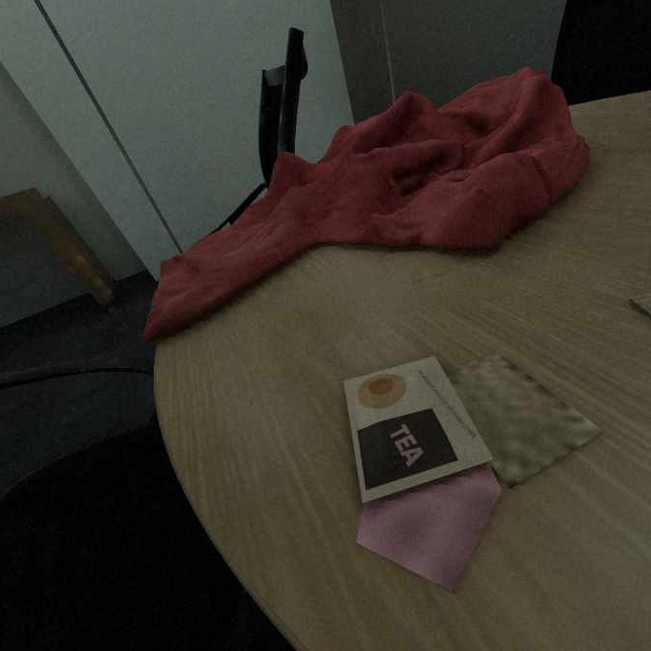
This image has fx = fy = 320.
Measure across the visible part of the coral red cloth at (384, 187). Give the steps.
Physical size ≈ 44.0 cm
Edges: (207, 235), (578, 135)
Size in pixels = sqrt((578 - 207)^2 + (235 - 135)^2) = 384 px
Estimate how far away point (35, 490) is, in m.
0.527
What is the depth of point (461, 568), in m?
0.098
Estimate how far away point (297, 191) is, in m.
0.358
